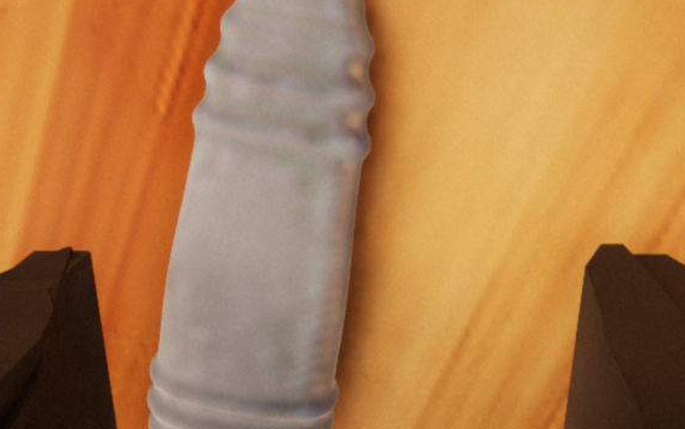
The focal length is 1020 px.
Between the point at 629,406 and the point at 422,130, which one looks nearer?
the point at 629,406

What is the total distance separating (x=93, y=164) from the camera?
0.127 metres

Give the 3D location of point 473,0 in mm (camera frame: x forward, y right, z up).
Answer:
(116, 15, 24)

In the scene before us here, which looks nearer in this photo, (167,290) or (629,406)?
(629,406)

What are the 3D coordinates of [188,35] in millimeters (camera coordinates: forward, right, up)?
(119, -18, 21)

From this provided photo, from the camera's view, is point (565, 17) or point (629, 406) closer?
point (629, 406)

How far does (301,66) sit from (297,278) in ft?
0.078

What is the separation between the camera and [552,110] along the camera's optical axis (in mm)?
122

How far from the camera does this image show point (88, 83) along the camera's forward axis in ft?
0.399

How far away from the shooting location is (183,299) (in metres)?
0.118

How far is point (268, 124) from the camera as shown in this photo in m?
0.108

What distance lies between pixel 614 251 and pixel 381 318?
0.179 ft

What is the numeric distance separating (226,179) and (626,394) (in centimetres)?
5.5

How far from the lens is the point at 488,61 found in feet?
0.391

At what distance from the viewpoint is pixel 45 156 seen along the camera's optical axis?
12.7 centimetres

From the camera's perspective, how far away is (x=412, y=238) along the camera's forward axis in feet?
0.430

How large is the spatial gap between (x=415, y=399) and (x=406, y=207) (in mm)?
31
